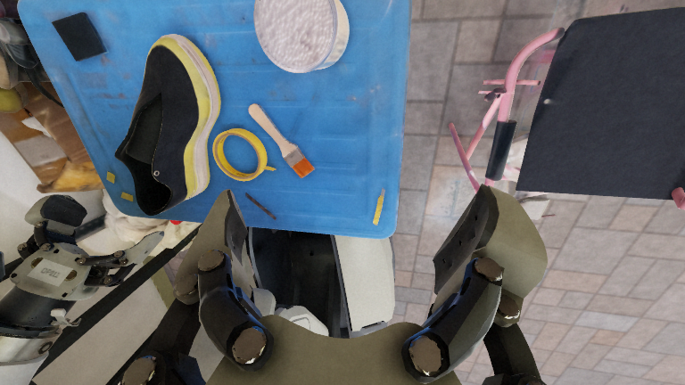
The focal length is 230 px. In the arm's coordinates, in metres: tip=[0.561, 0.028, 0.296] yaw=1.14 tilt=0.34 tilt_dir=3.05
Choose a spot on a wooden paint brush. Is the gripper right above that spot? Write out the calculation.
Wooden paint brush: pixel (301, 164)
Where the gripper would land: (370, 117)
Gap right in the picture ≈ -0.110 m
Gap up in the picture ≈ -0.080 m
Picture right, in the arm's axes = (cos(yaw), sin(yaw)) = (cos(1.14), sin(1.14)) = (0.418, 0.909)
Picture up, in the arm's axes = (-sin(yaw), cos(yaw)) = (-0.909, 0.418)
Move = gap right · picture right + gap up · picture up = -0.110 · (0.418, 0.909) + (-0.080) · (-0.909, 0.418) = (0.027, -0.133) m
New position = tip + move = (0.561, 0.028) + (0.027, -0.133) = (0.588, -0.105) m
Distance to move = √(0.027² + (-0.133)²) = 0.136 m
Lined up (within 0.02 m)? 0.136 ≥ 0.02, so no
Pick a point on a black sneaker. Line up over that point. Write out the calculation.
Black sneaker: pixel (179, 158)
Where the gripper would land: (370, 117)
Gap right in the picture ≈ -0.280 m
Gap up in the picture ≈ -0.061 m
Picture right, in the arm's axes = (cos(yaw), sin(yaw)) = (cos(1.14), sin(1.14)) = (0.418, 0.909)
Picture up, in the arm's axes = (-sin(yaw), cos(yaw)) = (-0.909, 0.418)
Move = gap right · picture right + gap up · picture up = -0.280 · (0.418, 0.909) + (-0.061) · (-0.909, 0.418) = (-0.062, -0.280) m
New position = tip + move = (0.561, 0.028) + (-0.062, -0.280) = (0.499, -0.252) m
Distance to move = √((-0.062)² + (-0.280)²) = 0.287 m
Lined up before moving (within 0.02 m)? 0.287 ≥ 0.02, so no
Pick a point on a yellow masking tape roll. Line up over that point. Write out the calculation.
Yellow masking tape roll: pixel (235, 131)
Where the gripper would land: (370, 117)
Gap right in the picture ≈ -0.212 m
Gap up in the picture ≈ -0.028 m
Picture right, in the arm's axes = (cos(yaw), sin(yaw)) = (cos(1.14), sin(1.14)) = (0.418, 0.909)
Picture up, in the arm's axes = (-sin(yaw), cos(yaw)) = (-0.909, 0.418)
Move = gap right · picture right + gap up · picture up = -0.212 · (0.418, 0.909) + (-0.028) · (-0.909, 0.418) = (-0.063, -0.204) m
New position = tip + move = (0.561, 0.028) + (-0.063, -0.204) = (0.498, -0.176) m
Distance to move = √((-0.063)² + (-0.204)²) = 0.214 m
Lined up before moving (within 0.02 m)? 0.214 ≥ 0.02, so no
